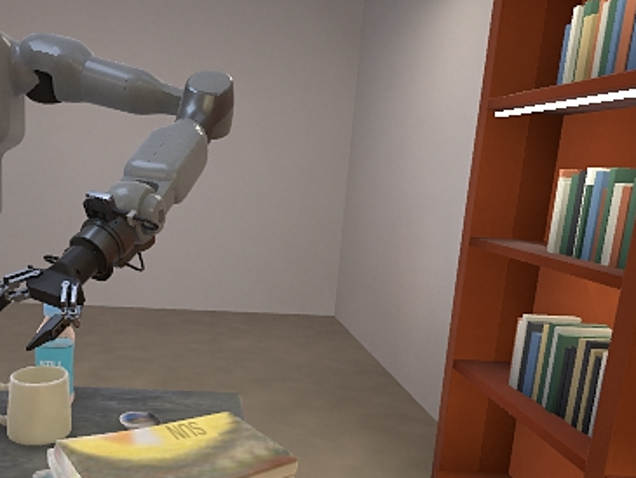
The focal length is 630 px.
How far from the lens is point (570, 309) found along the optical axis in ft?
6.84

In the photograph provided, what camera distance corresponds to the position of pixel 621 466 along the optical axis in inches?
56.94

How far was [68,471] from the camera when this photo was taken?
21.80 inches

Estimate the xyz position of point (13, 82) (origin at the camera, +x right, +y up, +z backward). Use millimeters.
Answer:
(-598, 306, -1197)

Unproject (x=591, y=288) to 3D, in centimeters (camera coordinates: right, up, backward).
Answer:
(79.8, -15.6, -199.7)

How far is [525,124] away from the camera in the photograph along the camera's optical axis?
2219 mm

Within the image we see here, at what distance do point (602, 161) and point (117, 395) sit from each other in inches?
63.29

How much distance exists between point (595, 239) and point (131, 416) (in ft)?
4.26

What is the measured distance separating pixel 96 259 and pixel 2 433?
0.934ft

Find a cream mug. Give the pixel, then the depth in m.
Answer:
(39, 403), 0.795 m

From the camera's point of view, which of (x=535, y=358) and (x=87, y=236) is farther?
(x=535, y=358)

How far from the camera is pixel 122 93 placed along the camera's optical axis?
1196 millimetres

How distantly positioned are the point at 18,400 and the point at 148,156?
1.414 ft

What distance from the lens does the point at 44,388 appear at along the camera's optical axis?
0.80 meters

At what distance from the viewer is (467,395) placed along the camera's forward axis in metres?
2.29

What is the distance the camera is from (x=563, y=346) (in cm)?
178.8
